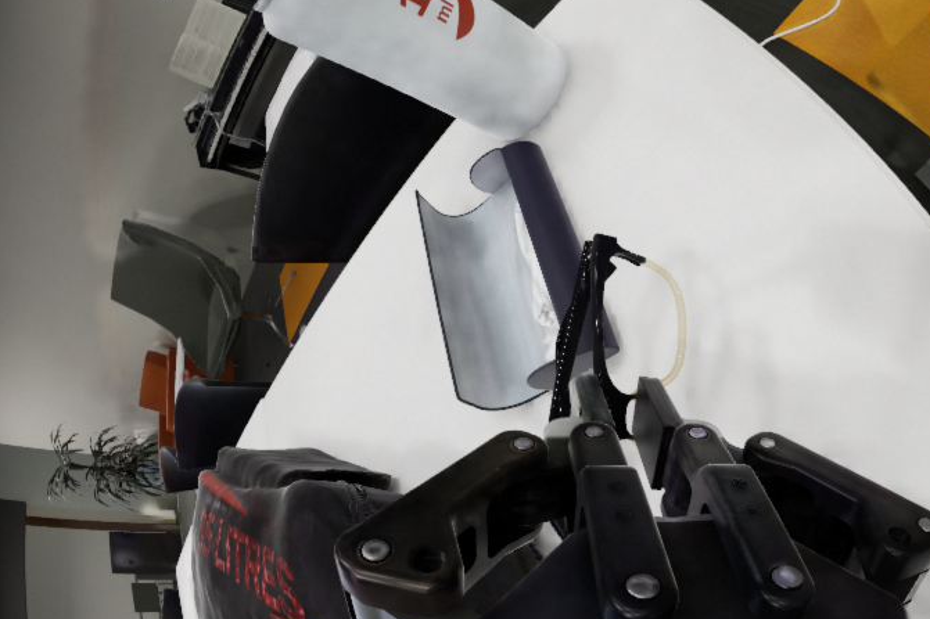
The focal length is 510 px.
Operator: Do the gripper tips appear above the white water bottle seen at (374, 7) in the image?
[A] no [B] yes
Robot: [A]
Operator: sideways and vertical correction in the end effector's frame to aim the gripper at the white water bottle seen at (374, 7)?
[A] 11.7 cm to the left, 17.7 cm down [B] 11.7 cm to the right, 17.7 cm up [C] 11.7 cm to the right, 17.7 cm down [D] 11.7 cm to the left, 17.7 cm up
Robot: [D]
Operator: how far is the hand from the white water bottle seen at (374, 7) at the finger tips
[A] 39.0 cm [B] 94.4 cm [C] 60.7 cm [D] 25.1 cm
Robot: [D]
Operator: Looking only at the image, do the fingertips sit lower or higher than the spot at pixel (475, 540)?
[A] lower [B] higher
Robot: [B]
